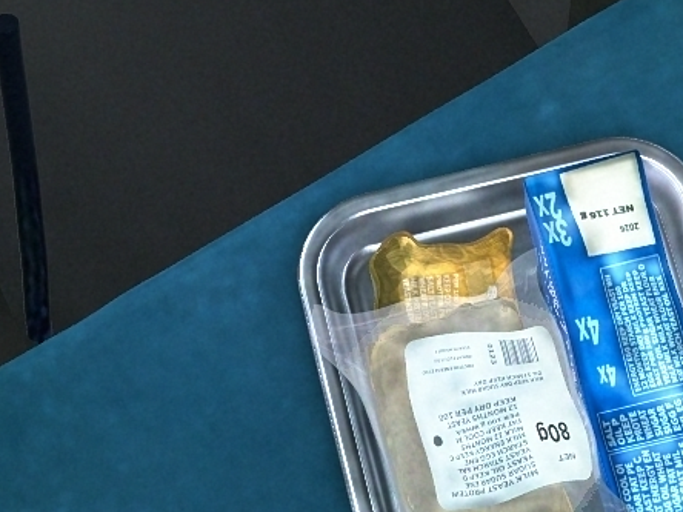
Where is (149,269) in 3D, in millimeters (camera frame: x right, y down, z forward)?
(-132, 10, 1894)

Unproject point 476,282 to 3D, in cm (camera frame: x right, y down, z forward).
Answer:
(6.0, 1.2, 121.2)

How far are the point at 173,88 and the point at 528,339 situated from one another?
82.3cm

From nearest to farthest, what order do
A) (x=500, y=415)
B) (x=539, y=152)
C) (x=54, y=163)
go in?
1. (x=500, y=415)
2. (x=539, y=152)
3. (x=54, y=163)

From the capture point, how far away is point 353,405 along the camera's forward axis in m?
1.207

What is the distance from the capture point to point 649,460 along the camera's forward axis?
1.163 m

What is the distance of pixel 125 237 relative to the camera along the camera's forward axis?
1.903 m

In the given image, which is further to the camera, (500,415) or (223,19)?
(223,19)

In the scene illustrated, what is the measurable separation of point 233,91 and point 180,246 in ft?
0.400

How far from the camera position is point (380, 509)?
1.191 meters

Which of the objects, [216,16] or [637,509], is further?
[216,16]

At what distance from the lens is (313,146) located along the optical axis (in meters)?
1.922

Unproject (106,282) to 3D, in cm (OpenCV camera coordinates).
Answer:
(-16.2, 1.8, 189.2)

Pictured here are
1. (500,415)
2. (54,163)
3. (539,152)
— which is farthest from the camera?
(54,163)

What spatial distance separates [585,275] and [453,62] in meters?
0.766

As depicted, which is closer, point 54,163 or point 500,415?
point 500,415

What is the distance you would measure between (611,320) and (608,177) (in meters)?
0.065

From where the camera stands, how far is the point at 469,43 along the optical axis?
1.946m

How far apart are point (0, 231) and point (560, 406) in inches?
32.70

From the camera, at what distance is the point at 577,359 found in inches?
46.47

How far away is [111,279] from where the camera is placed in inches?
74.51

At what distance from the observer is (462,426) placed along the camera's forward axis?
44.84 inches

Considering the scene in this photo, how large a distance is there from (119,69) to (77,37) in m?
0.040
